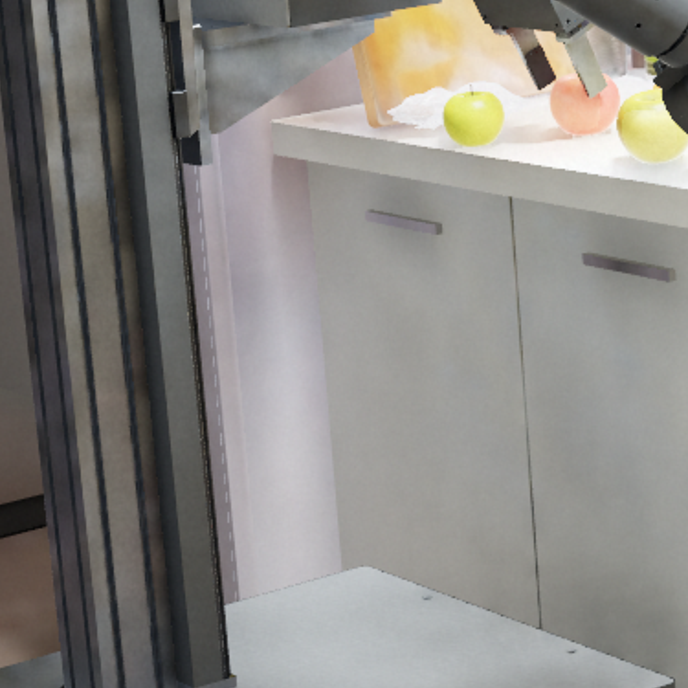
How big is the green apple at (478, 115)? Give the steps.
Physical size ≈ 6.6 cm
Edge pixels: (442, 115), (504, 115)
Apparent size = 504 - 442 = 62 px
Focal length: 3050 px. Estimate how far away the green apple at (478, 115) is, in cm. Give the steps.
Distance = focal length × physical size / apparent size = 3050 × 6.6 / 62 = 324.7 cm
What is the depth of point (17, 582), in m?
4.507
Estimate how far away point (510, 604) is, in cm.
341.7
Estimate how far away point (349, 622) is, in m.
3.201
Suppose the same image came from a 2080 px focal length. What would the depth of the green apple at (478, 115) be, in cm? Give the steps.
Distance = focal length × physical size / apparent size = 2080 × 6.6 / 62 = 221.4 cm
